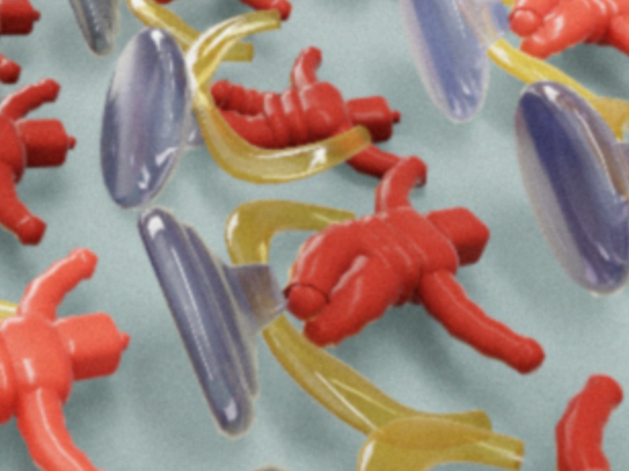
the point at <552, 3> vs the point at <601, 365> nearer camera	The point at <601, 365>.
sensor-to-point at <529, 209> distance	20.2 centimetres.
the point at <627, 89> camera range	22.9 centimetres.
